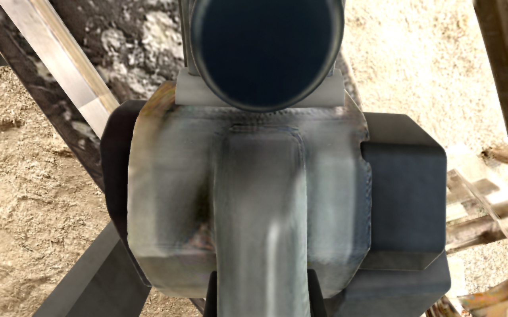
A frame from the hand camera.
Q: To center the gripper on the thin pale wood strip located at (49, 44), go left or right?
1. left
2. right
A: 1
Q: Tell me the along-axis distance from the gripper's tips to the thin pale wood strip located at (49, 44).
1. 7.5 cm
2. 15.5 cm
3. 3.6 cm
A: 2
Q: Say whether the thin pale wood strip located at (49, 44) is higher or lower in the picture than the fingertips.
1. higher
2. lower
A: 1
